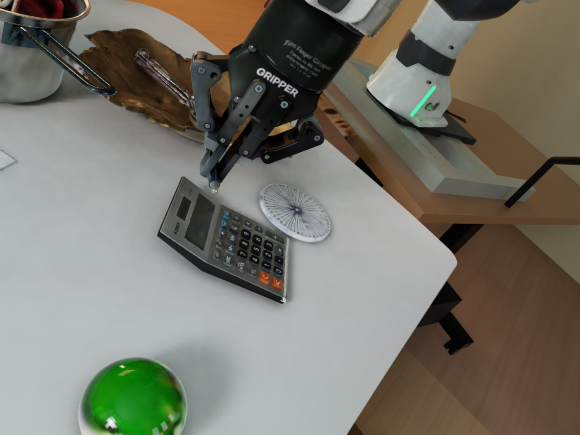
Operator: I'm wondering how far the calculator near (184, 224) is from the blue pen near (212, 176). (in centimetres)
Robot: Between the blue pen near (212, 176) and the calculator near (184, 224), the distance is 6.5 cm.
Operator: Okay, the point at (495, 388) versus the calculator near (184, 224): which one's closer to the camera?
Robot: The point at (495, 388) and the calculator near (184, 224) differ in depth, and the closer of them is the calculator near (184, 224).
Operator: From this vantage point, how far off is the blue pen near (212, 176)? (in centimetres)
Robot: The estimated depth of the blue pen near (212, 176) from the camera is 41.9 cm.
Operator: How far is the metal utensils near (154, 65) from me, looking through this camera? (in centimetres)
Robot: As far as I can tell, the metal utensils near (154, 65) are 65.1 cm from the camera.
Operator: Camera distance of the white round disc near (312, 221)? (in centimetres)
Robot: Measured from the camera, the white round disc near (312, 221) is 60.6 cm away.
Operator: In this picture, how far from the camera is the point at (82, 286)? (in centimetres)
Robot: Looking through the camera, the point at (82, 286) is about 37.7 cm away.
